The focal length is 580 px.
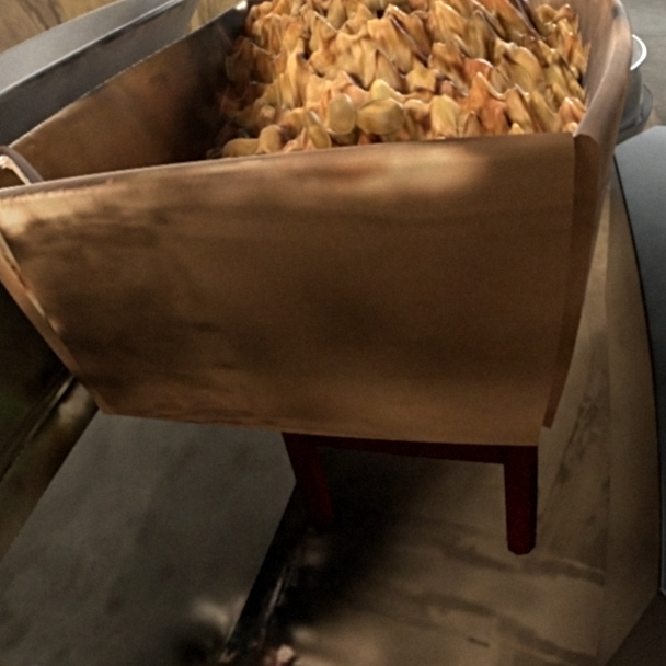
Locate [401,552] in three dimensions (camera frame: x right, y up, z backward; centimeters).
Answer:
(7.1, -21.9, -54.4)

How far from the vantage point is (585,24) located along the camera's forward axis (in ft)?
1.189

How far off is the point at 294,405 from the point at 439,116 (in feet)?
0.626

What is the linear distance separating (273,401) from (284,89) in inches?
10.22

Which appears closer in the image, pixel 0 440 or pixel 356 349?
pixel 356 349

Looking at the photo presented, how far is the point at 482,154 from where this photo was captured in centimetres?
15.8

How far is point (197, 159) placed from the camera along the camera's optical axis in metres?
0.416

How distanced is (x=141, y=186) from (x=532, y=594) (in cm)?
48.2

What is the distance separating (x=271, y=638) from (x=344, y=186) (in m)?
0.476

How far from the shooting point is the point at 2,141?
0.332m

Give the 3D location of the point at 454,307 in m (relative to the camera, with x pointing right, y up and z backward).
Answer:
(0.043, 0.009, -0.203)

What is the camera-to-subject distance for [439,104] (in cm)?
32.4

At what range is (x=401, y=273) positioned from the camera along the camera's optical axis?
197 millimetres

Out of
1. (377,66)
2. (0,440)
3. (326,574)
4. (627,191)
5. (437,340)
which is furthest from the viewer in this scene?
(326,574)

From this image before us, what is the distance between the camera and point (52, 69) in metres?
0.306

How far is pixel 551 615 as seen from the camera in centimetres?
45.7

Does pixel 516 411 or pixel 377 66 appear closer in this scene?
pixel 516 411
